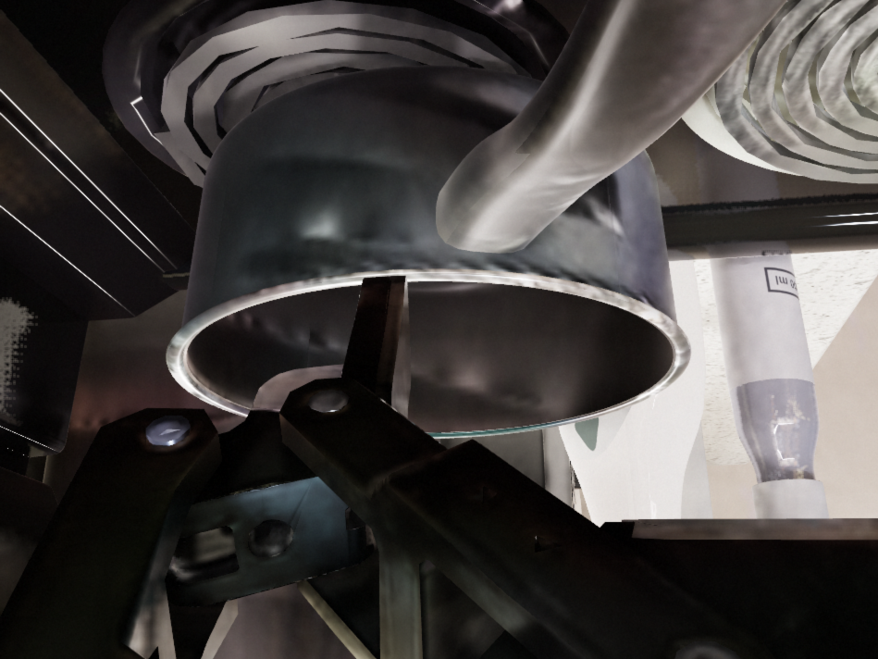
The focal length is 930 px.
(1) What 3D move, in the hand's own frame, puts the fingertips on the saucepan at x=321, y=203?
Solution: left 3.1in, down 1.0in, forward 4.7in
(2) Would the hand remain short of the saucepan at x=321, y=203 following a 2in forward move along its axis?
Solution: yes
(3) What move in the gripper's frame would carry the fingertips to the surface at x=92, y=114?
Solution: left 7.1in, down 0.7in, forward 8.1in
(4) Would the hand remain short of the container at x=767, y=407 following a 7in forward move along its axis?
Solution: yes
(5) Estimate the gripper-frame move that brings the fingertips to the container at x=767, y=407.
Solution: right 4.6in, down 7.0in, forward 9.6in
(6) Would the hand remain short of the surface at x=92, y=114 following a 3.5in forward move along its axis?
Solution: yes
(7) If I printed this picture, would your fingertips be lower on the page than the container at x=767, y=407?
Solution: no
